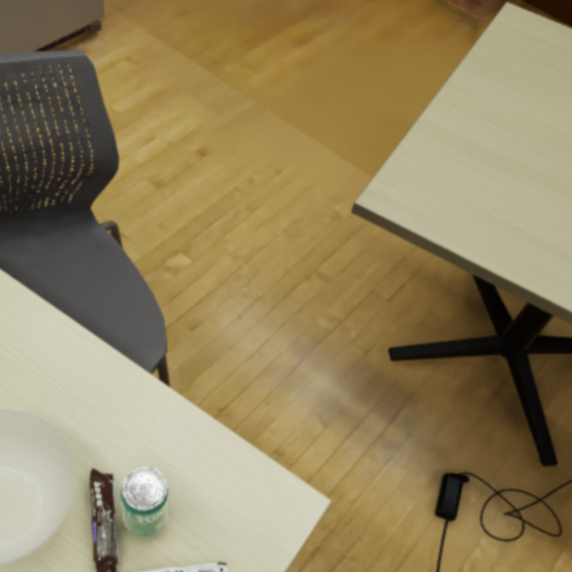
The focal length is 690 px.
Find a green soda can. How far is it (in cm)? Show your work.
Position in the image: (143, 498)
Edge pixels: (121, 502), (166, 502)
Size in pixels = 166 − 121 = 45 px
Physical size ≈ 5.5 cm
Depth = focal length × physical size ÷ size in pixels = 690 × 5.5 ÷ 45 = 84.3 cm
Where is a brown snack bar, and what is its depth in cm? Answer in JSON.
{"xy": [108, 548], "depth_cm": 86.5}
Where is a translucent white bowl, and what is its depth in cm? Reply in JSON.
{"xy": [21, 488], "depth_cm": 91.7}
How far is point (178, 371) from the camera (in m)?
1.871
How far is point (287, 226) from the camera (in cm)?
222.5
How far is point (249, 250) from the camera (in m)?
2.147
